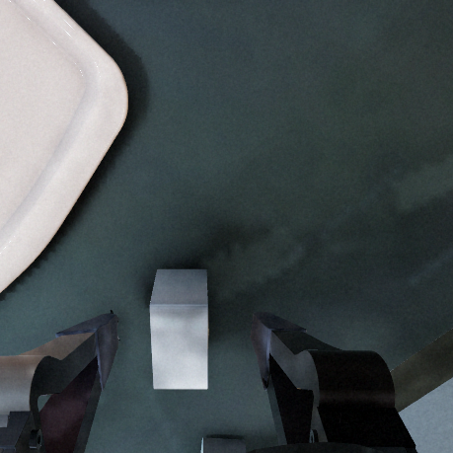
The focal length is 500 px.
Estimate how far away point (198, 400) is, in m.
0.239
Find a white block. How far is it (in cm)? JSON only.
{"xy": [182, 347], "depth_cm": 18.5}
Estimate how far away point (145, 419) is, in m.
0.244
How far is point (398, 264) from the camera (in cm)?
21.1
